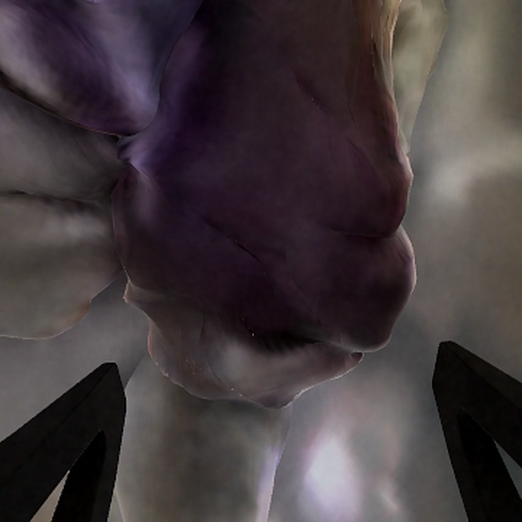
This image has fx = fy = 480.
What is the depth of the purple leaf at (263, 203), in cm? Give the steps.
True size ≈ 6.4 cm
Edges: (111, 208), (408, 199)
Size in pixels = sqrt((408 - 111)^2 + (208 - 199)^2) = 297 px
Depth = focal length * true size / size in pixels = 480 * 6.4 / 297 = 10.3 cm
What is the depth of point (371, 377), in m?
0.137
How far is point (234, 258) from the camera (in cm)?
9.8
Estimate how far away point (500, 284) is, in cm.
11.9
